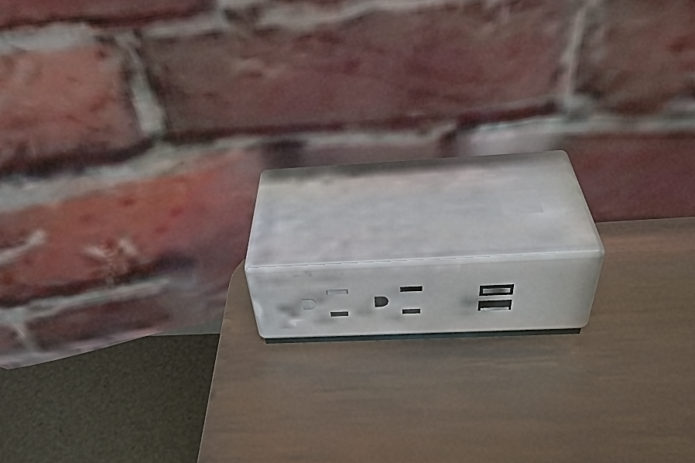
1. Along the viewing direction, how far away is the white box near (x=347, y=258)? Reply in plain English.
Approximately 27.4 centimeters.
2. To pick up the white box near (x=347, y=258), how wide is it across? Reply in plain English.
Roughly 8.2 centimeters.
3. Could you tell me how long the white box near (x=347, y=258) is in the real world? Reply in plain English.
Roughly 13.8 centimeters.
